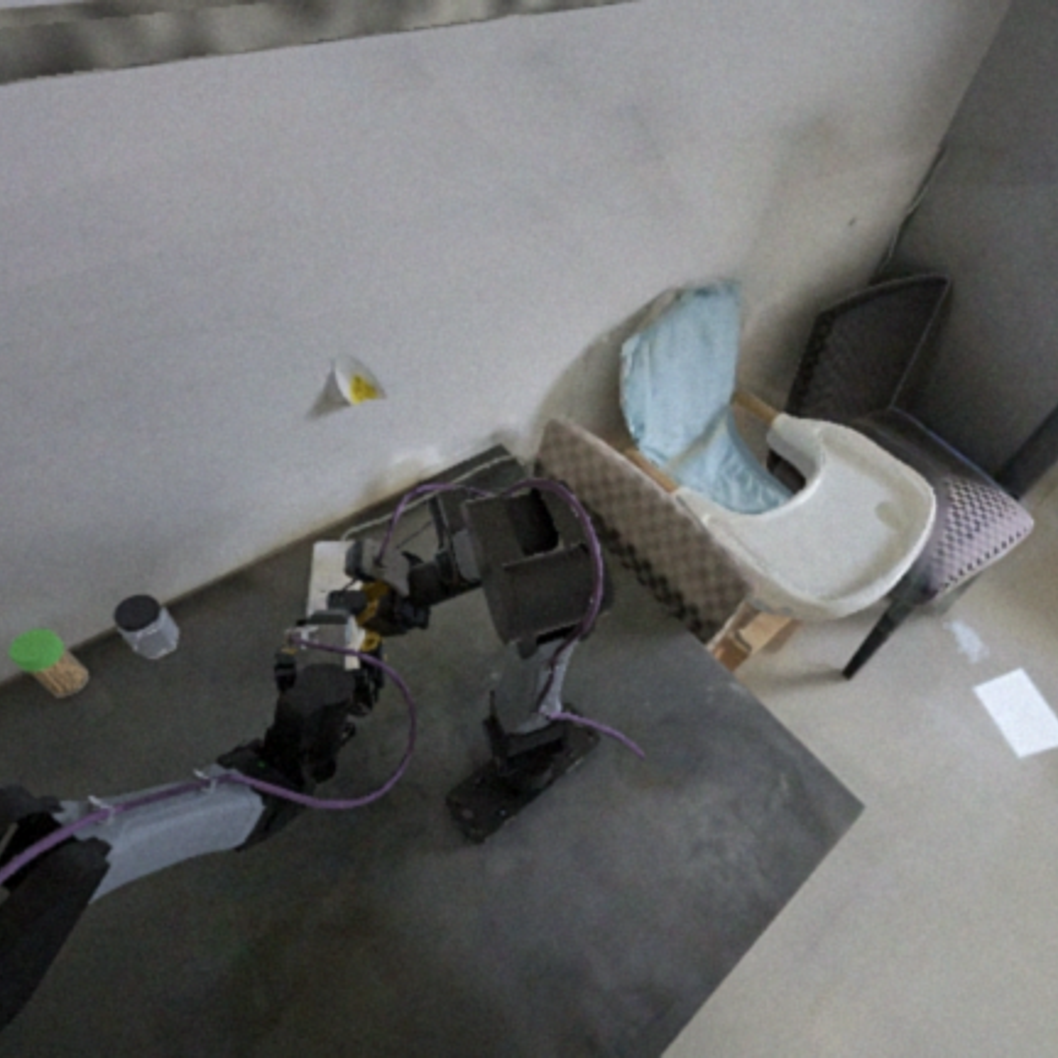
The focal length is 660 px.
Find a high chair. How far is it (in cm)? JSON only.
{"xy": [816, 549], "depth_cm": 119.7}
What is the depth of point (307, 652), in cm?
73.3
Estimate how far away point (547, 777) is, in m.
0.791
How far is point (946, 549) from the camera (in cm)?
156.6
